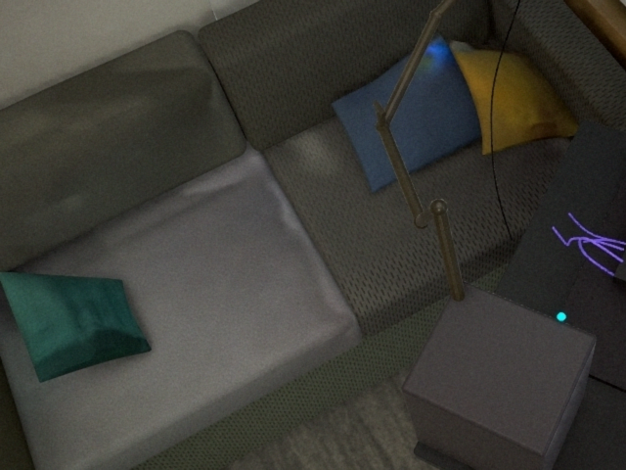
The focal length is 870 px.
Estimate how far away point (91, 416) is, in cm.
182.7
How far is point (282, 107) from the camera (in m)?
2.00
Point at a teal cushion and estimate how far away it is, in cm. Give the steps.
Position in the image: (95, 317)
Opposite edges: (18, 328), (126, 297)
Size in the image = √((126 - 18)² + (328 - 297)²) = 112 px
Real size ≈ 23.6 cm
Depth = focal length · real size / size in the image = 870 · 23.6 / 112 = 183.3 cm
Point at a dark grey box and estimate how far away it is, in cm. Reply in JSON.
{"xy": [484, 353], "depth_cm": 120.6}
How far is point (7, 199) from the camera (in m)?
1.84
